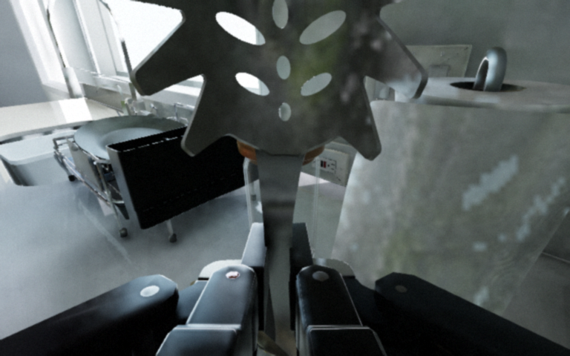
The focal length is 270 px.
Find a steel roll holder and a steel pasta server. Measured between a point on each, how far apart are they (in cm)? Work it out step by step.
Steel roll holder: at (496, 56), depth ≈ 15.5 cm
Steel pasta server: at (318, 113), depth ≈ 8.3 cm
Gap in the image plane ≈ 12.3 cm
Depth gap = 15.5 - 8.3 = 7.2 cm
Distance = sqrt(gap in the image plane^2 + depth gap^2) = sqrt(12.3^2 + 7.2^2) = 14.3 cm
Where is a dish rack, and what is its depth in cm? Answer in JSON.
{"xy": [90, 176], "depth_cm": 51.1}
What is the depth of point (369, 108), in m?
0.069
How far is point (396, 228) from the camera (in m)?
0.171
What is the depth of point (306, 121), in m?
0.084
